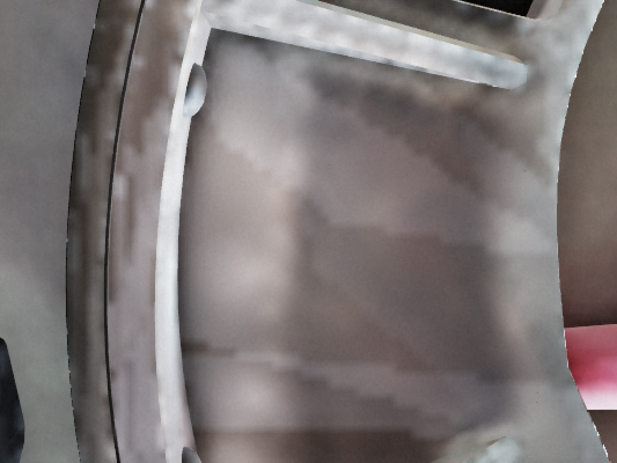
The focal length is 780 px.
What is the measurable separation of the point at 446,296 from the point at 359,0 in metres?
0.032

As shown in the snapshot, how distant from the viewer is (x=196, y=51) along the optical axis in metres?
0.070

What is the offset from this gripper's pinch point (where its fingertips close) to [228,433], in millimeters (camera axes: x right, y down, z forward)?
(-21, 6, 0)

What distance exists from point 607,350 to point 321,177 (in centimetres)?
5.8

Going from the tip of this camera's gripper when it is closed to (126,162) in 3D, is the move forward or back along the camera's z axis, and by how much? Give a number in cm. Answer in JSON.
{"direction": "back", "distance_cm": 2.0}

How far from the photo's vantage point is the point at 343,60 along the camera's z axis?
79 mm

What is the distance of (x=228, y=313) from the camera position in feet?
0.270

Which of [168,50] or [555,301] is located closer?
[168,50]

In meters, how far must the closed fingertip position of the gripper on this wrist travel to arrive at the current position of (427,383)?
0.001

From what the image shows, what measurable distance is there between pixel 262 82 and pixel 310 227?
0.016m

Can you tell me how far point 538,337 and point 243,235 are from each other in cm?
3.4

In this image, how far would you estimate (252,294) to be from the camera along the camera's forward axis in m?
0.082

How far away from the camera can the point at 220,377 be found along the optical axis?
0.273ft

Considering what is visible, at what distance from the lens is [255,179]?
0.080 meters

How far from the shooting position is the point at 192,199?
0.080 m

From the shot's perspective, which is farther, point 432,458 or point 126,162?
point 432,458

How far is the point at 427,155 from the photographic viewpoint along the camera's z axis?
0.081 metres

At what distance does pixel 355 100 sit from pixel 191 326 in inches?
1.16

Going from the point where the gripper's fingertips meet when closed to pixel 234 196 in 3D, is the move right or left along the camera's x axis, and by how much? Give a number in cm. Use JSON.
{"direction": "left", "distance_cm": 2.0}

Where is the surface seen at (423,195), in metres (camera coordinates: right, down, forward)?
(0.012, -0.004, 0.081)

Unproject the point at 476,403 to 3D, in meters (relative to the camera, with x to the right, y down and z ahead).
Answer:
(0.018, 0.019, 0.085)

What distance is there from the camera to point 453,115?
8.0 centimetres

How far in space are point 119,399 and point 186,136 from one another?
0.088 feet

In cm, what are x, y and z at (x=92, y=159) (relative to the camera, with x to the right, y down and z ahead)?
(-1.8, -0.6, 6.4)
